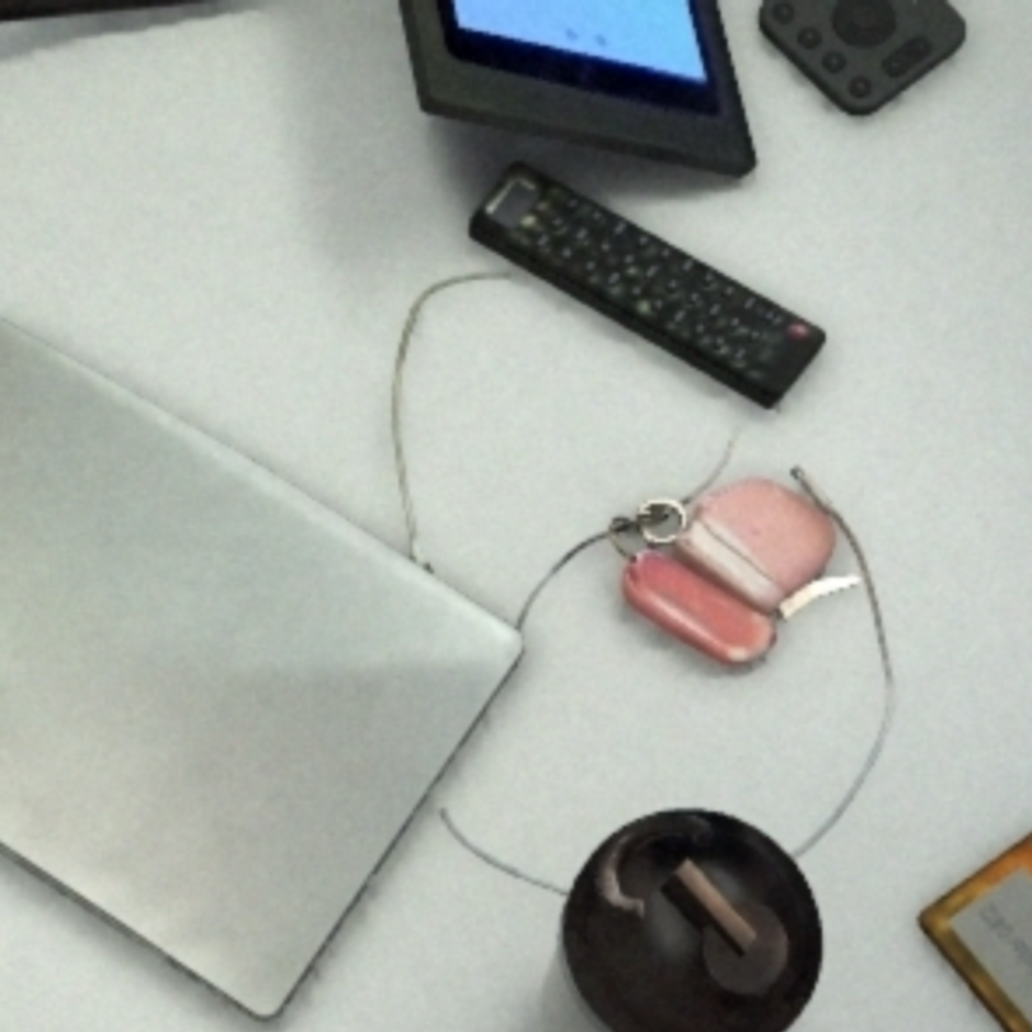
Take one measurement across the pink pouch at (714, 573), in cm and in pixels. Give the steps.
Physical size: about 10.1 cm
Edges: (639, 611), (828, 517)
Apparent size = sqrt((828 - 639)^2 + (611 - 517)^2) = 211 px
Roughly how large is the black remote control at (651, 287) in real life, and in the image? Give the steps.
Physical size: about 18.0 cm
Edges: (486, 193), (802, 374)
Apparent size = sqrt((802 - 486)^2 + (374 - 193)^2) = 364 px
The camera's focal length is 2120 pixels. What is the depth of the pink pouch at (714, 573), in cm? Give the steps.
Depth = focal length * physical size / apparent size = 2120 * 10.1 / 211 = 101.5 cm
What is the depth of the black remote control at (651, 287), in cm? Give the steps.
Depth = focal length * physical size / apparent size = 2120 * 18.0 / 364 = 104.8 cm
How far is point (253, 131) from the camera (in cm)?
109.2
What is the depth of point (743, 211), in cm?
107.5
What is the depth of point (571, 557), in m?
1.019
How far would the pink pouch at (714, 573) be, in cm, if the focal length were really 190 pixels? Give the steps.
Depth = focal length * physical size / apparent size = 190 * 10.1 / 211 = 9.1 cm
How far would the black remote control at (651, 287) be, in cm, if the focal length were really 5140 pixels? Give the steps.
Depth = focal length * physical size / apparent size = 5140 * 18.0 / 364 = 254.2 cm
